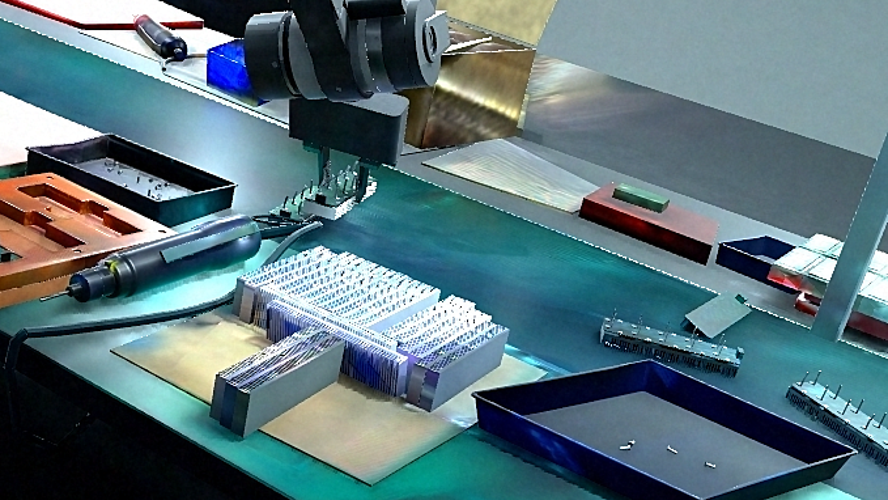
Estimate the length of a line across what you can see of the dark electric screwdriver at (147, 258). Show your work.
Real span ≈ 4.9 cm
Endpoints: (143, 243), (156, 287)
Apparent span = √((156 − 143)² + (287 − 243)²) = 46 px
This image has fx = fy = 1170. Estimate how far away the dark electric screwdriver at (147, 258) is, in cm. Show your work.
Distance from the camera = focal length × real span ÷ apparent span = 1170 × 4.9 ÷ 46 = 124.6 cm
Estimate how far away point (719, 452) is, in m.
1.199
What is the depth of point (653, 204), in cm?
184.7
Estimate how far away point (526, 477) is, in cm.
108.0
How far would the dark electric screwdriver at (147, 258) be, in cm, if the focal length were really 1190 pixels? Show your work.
Distance from the camera = focal length × real span ÷ apparent span = 1190 × 4.9 ÷ 46 = 126.8 cm
